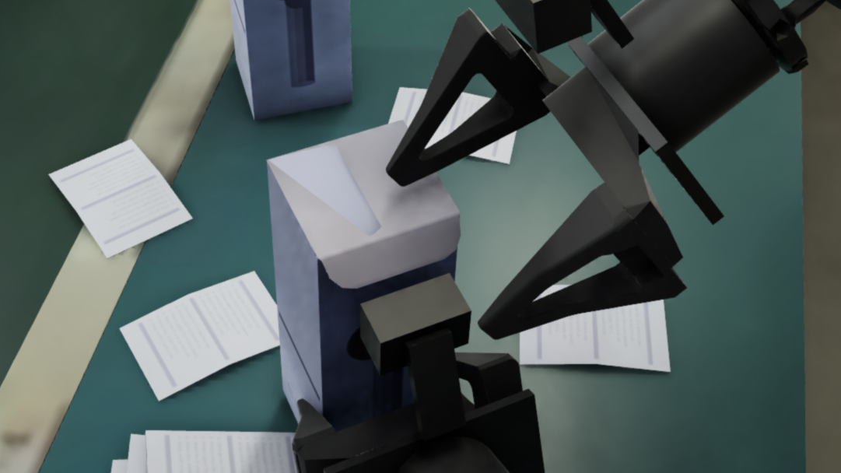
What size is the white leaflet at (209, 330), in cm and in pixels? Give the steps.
Actual span ≈ 8.4 cm
Endpoints: (138, 364), (274, 301)
Span in the image = √((274 - 138)² + (364 - 301)²) = 150 px
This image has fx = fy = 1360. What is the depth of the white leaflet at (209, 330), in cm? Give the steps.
Depth = focal length · actual span / span in the image = 1360 · 8.4 / 150 = 76.2 cm
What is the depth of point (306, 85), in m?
0.893
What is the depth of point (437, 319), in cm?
57.4
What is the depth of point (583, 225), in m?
0.502
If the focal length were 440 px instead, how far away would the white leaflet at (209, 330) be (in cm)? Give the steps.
Depth = focal length · actual span / span in the image = 440 · 8.4 / 150 = 24.6 cm
